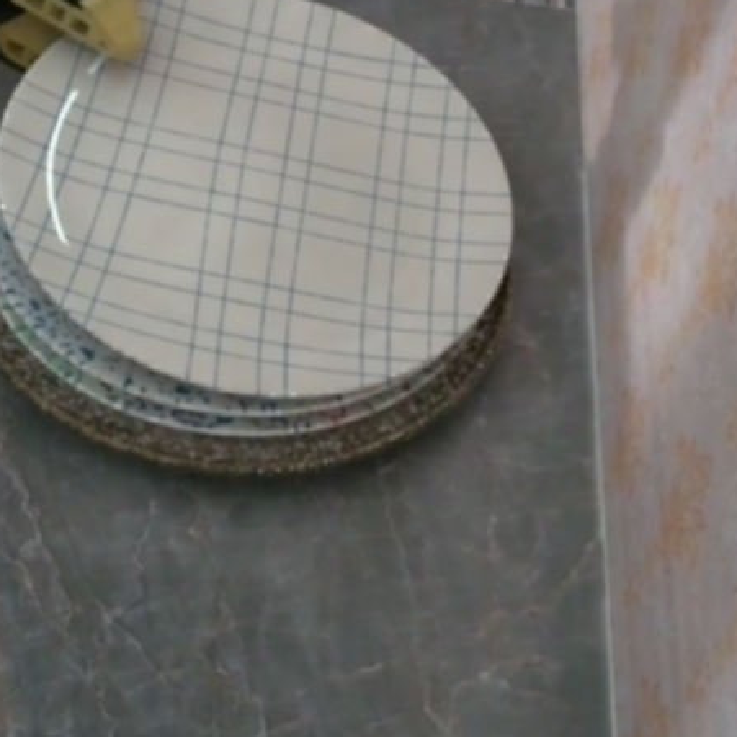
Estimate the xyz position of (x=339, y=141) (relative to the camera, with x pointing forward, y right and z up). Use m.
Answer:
(0.696, -0.015, 0.117)

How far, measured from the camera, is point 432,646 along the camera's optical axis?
22.76 inches

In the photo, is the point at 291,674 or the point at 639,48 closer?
the point at 291,674

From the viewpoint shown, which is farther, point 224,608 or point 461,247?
point 461,247

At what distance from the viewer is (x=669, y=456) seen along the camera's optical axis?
55.1 cm

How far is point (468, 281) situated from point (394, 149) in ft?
0.297

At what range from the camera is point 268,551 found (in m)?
0.596

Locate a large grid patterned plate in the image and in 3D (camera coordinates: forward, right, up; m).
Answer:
[296,231], at (0.659, -0.035, 0.066)

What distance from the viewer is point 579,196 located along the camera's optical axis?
76.0 cm

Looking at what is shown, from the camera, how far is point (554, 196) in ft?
2.487

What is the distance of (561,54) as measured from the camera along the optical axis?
838 millimetres

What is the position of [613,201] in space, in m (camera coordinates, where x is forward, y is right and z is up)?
(0.706, 0.127, 0.086)

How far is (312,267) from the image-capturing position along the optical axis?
650 mm

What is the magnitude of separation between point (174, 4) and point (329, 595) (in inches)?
12.81

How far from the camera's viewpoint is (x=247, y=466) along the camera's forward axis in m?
0.592

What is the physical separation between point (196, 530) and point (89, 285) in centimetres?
12.0

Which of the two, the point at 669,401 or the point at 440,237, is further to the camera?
the point at 440,237

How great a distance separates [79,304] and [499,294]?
0.677 feet
